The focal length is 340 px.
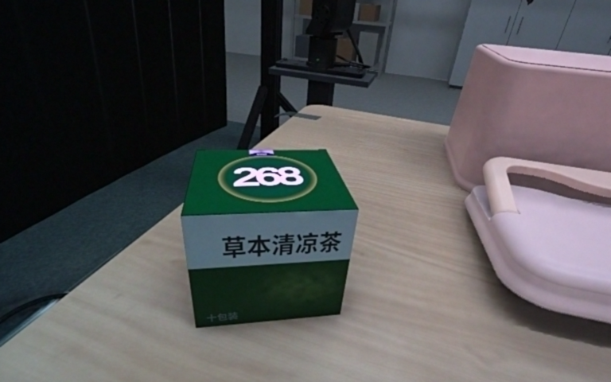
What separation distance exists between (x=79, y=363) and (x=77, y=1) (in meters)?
1.334

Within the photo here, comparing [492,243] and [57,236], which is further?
[57,236]

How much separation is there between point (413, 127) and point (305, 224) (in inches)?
15.80

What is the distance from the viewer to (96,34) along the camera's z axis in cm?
124.0

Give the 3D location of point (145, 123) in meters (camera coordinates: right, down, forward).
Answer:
(-0.724, -0.304, 1.552)

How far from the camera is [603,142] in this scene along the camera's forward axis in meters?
0.297

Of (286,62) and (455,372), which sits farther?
(286,62)

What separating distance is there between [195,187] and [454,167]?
303 mm

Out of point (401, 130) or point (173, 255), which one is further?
point (401, 130)

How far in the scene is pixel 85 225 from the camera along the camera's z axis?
1.216 metres

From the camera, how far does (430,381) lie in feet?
0.568

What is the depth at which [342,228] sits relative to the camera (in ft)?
0.562

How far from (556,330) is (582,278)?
0.041 meters

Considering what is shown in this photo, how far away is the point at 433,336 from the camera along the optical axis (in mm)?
197

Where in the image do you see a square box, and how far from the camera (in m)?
(244, 223), 0.160 m

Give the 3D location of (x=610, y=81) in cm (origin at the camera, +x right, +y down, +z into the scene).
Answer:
(24.5, -8.8, 27.6)

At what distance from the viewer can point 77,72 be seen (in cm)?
118.5

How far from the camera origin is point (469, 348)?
19.2cm
